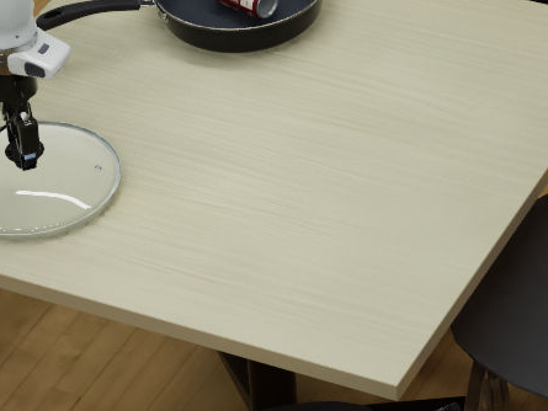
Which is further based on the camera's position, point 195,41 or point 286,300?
point 195,41

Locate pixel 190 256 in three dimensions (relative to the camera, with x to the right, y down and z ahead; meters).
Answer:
(-0.119, 0.073, 4.278)

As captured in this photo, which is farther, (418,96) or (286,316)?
(418,96)

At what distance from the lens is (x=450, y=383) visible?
16.661 ft

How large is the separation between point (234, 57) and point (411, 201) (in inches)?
18.25

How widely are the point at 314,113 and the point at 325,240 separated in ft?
1.005

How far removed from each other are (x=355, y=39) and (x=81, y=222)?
592 mm

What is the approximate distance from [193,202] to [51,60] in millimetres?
312

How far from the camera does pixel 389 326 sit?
162.60 inches

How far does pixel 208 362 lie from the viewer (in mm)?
5169

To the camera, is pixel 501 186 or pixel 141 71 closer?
pixel 501 186

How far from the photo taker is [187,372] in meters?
5.153

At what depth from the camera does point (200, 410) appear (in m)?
5.073

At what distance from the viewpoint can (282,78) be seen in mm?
4607

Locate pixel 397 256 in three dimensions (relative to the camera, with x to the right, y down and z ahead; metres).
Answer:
(0.174, 0.072, 4.249)

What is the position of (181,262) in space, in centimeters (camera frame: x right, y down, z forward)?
(-13.1, 8.1, 426.8)

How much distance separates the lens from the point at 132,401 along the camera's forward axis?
16.745 ft

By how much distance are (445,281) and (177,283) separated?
0.375m

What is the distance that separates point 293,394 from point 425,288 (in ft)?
2.259

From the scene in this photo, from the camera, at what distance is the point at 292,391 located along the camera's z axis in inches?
189.81

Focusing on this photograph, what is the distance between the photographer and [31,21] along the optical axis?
13.916 ft
